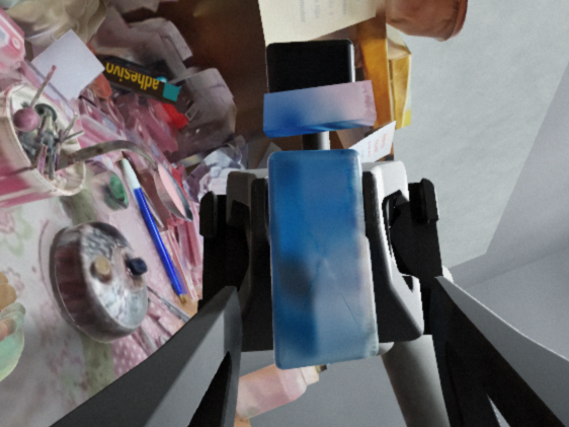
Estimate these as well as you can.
I'd like to know the width of the metal alcohol burner at (x=107, y=273).
A. 10.0 cm
B. 6.0 cm
C. 3.6 cm
B
which one closer to camera, the blue rectangular block at (x=331, y=300) or the metal alcohol burner at (x=107, y=273)?
A. the metal alcohol burner
B. the blue rectangular block
B
